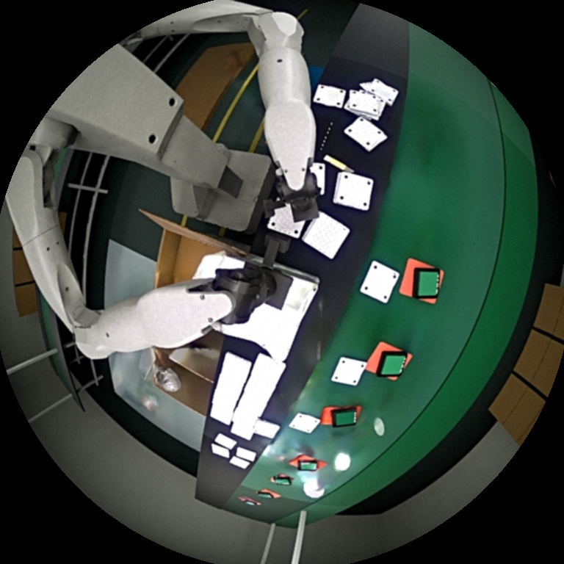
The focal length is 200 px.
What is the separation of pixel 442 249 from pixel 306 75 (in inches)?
25.74

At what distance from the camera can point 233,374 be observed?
70.2cm

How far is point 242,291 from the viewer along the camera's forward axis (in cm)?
24.0

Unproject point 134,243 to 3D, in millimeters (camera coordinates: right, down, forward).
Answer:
(-1452, -380, 1573)

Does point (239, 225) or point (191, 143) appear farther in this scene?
point (239, 225)

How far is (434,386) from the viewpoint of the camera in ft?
1.959

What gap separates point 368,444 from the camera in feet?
2.261

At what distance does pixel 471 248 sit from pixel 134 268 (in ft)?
8.064

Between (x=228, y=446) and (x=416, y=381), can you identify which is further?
(x=228, y=446)

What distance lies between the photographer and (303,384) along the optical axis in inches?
26.49

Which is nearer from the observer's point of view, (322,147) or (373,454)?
(322,147)

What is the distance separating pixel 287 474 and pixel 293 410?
2.119 feet

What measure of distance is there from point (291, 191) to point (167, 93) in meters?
0.438

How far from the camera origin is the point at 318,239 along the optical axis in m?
0.580

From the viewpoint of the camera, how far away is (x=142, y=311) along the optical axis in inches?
9.85

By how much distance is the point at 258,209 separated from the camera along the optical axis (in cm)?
116.5

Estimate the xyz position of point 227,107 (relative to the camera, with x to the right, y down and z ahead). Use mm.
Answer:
(-480, -1530, 1234)
